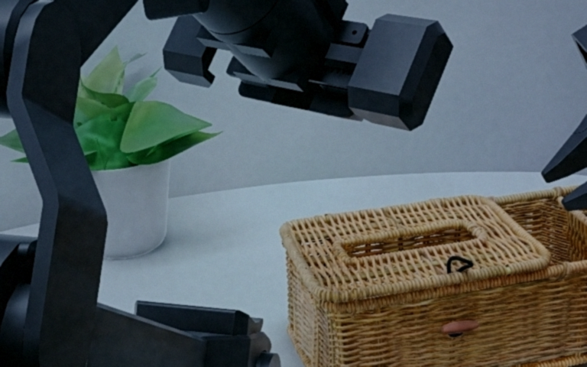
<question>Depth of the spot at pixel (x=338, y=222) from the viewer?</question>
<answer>787 millimeters</answer>
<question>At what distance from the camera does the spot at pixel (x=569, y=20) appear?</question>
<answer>1267 millimeters</answer>
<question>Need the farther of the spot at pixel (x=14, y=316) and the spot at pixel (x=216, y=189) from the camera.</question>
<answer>The spot at pixel (x=216, y=189)</answer>
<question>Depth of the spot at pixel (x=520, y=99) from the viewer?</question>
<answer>1277 millimeters</answer>
